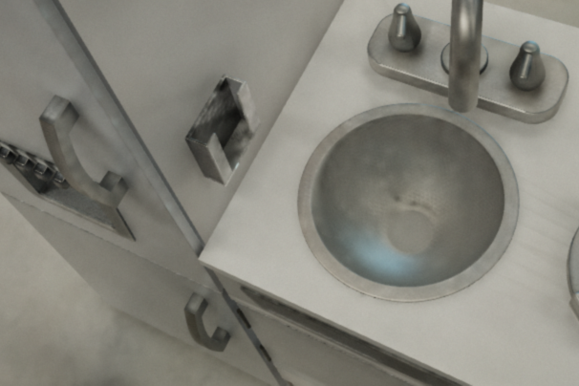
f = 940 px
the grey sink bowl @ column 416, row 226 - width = 164 mm
